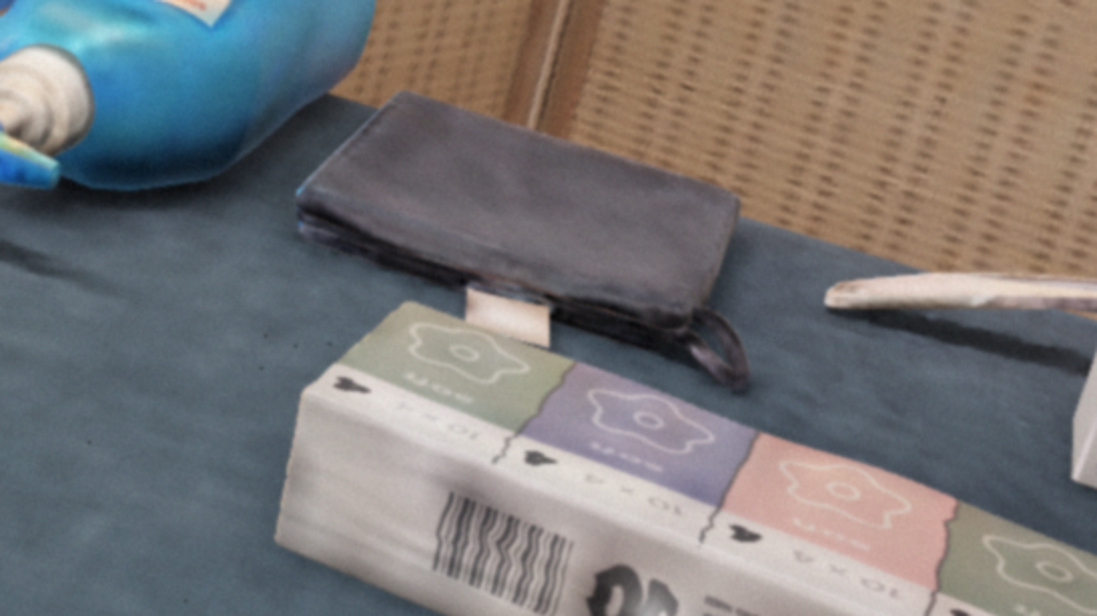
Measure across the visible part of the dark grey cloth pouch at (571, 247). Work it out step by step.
Real size ≈ 15.0 cm
Edges: (317, 170), (710, 290)
Size in the image = √((710 − 317)² + (290 − 170)²) = 411 px
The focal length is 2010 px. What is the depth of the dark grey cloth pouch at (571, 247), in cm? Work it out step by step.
Distance from the camera = focal length × real size ÷ size in the image = 2010 × 15.0 ÷ 411 = 73.4 cm
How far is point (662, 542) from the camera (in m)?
0.49
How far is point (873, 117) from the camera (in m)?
1.55
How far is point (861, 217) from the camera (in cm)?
156.0
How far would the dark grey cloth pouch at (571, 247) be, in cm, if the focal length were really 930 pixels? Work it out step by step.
Distance from the camera = focal length × real size ÷ size in the image = 930 × 15.0 ÷ 411 = 33.9 cm
